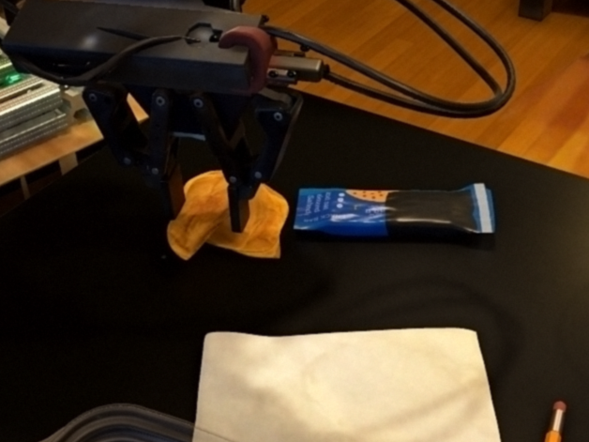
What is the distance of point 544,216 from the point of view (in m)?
0.673

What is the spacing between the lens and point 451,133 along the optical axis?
2142 millimetres

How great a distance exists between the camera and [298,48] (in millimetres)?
2503

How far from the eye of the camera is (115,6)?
499 millimetres

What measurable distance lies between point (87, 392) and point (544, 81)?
1.951 metres

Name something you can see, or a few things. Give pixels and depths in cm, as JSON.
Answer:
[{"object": "snack packet", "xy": [386, 220], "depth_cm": 65.3}]

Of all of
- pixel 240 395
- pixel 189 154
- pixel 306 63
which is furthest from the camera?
pixel 189 154

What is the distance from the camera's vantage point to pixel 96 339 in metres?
0.595

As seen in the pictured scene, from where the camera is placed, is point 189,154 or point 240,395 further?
point 189,154

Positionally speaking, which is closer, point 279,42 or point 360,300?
point 360,300

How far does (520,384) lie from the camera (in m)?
0.547

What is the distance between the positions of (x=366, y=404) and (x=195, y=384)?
0.101m

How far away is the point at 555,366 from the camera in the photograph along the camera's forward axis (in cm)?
55.7

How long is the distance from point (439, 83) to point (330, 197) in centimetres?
171.5

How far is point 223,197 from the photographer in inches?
26.16

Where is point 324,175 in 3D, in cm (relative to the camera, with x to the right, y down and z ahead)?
(2.3, -3.4, 72.5)

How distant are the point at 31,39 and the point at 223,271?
0.694 ft

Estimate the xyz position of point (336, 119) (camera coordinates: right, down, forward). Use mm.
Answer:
(35, -84, 790)
